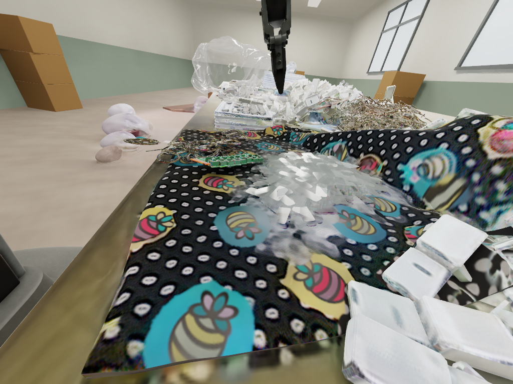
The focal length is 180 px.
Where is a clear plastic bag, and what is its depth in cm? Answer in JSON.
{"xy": [225, 58], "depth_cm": 71.7}
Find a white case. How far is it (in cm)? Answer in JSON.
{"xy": [458, 244], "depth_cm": 9.0}
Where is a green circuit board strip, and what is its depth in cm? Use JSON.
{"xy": [218, 161], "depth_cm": 14.9}
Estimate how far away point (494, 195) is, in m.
0.127
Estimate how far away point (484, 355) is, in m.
0.061
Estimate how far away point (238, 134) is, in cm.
24.1
